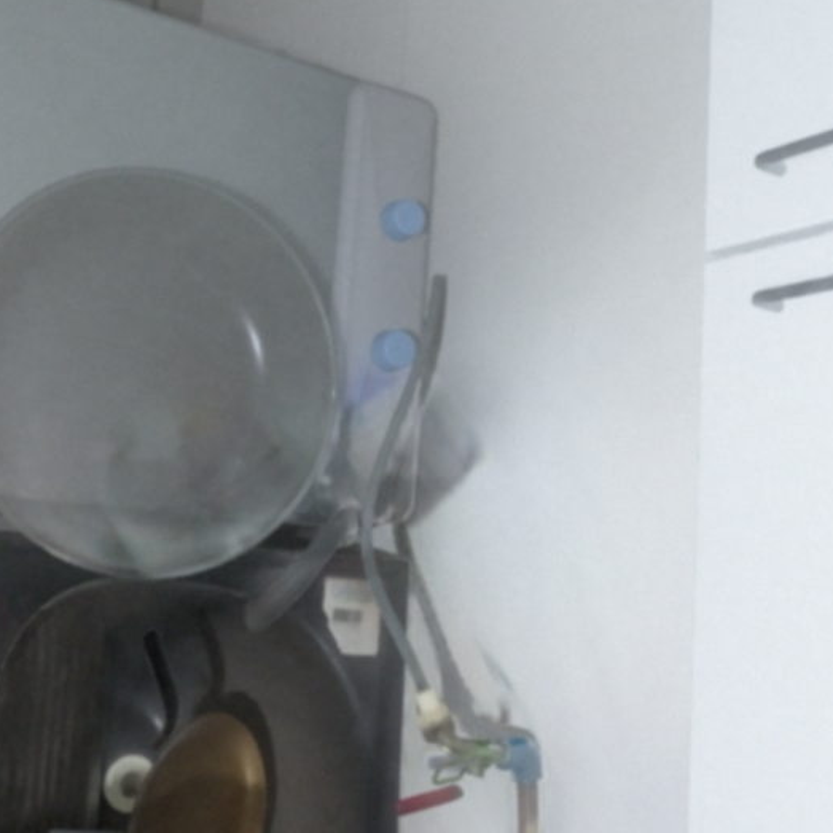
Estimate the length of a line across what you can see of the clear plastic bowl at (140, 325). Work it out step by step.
Physical span ≈ 41.9 cm
Opposite edges: (0, 512), (280, 232)
Apparent span = √((280 − 0)² + (512 − 232)²) = 396 px
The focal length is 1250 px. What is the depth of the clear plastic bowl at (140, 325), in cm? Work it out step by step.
Depth = focal length × physical span / apparent span = 1250 × 41.9 / 396 = 132.3 cm
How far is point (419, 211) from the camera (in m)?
1.487
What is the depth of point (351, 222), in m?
1.486
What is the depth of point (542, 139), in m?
1.402
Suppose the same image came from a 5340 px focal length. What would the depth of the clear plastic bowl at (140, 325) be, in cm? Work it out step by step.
Depth = focal length × physical span / apparent span = 5340 × 41.9 / 396 = 565.0 cm
